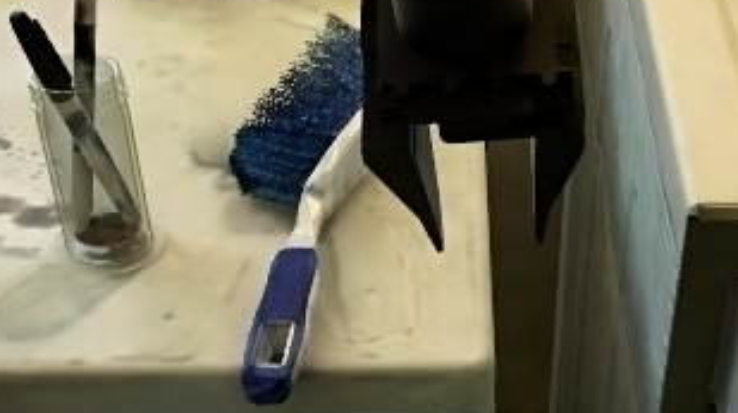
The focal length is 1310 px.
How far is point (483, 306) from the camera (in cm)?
67.4
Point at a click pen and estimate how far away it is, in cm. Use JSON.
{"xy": [87, 65], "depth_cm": 64.9}
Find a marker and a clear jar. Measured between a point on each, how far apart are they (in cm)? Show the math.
Marker: at (39, 48), depth ≈ 61.2 cm
Clear jar: at (94, 180), depth ≈ 65.4 cm
Difference in the image plane ≈ 5.8 cm
Depth difference = 65.4 - 61.2 = 4.2 cm
Total distance = sqrt(difference in the image plane^2 + depth difference^2) = sqrt(5.8^2 + 4.2^2) = 7.2 cm
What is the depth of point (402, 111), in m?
0.535
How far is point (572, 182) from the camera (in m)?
1.289
